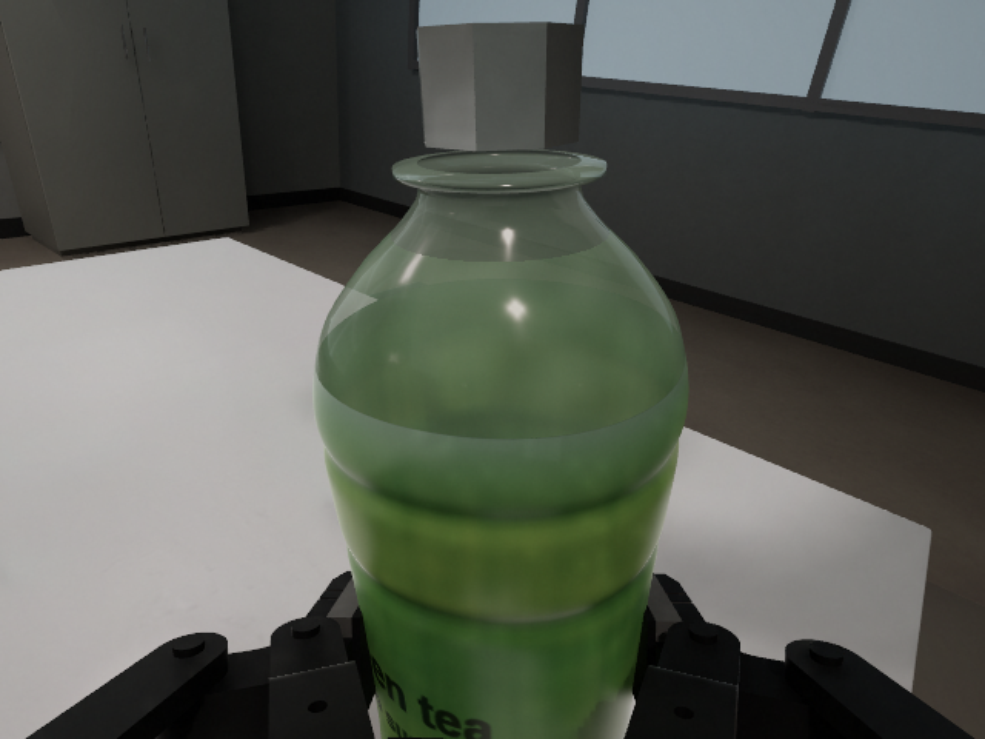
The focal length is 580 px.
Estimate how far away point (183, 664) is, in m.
0.094
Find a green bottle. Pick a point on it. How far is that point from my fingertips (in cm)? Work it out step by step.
Where the fingertips would meet: at (504, 594), depth ≈ 14.5 cm
Green bottle: at (462, 431), depth ≈ 7.5 cm
Forward = object depth - fingertip depth = 7.5 - 14.5 = -7.0 cm
Right of the fingertips ≈ -0.7 cm
Down from the fingertips ≈ -4.8 cm
Straight-line distance = sqrt(forward^2 + right^2 + down^2) = sqrt((-7.0)^2 + (-0.7)^2 + (-4.8)^2) = 8.5 cm
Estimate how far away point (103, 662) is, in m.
0.240
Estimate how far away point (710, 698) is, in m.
0.077
